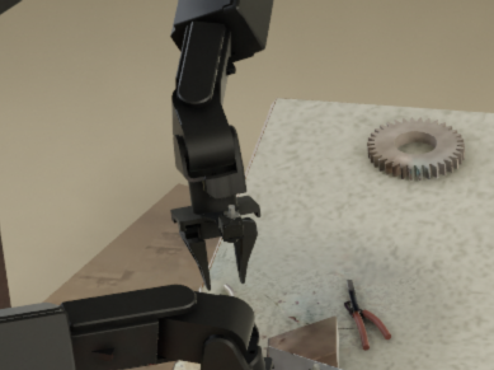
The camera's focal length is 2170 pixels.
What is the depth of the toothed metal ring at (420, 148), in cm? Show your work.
Physical span ≈ 13.7 cm
Opposite edges: (367, 148), (464, 148)
Apparent span = 464 − 367 = 97 px
Depth = focal length × physical span / apparent span = 2170 × 13.7 / 97 = 306.5 cm
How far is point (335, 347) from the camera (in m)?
2.67
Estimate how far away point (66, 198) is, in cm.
443.4
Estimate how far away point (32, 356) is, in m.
2.32
